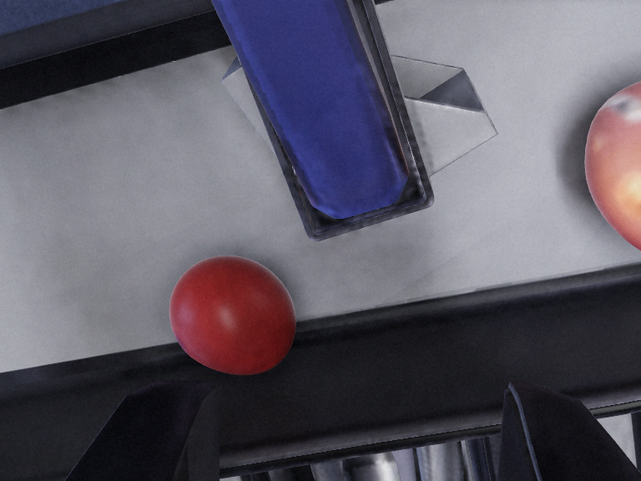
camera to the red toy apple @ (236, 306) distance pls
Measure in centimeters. 20.8 cm.
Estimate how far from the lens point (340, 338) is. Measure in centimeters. 24.1 cm.
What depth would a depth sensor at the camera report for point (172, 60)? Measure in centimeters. 21.5 cm.
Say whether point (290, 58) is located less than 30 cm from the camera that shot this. Yep.
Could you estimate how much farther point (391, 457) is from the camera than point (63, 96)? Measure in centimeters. 3.3 cm.
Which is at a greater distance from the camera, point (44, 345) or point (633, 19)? Point (44, 345).
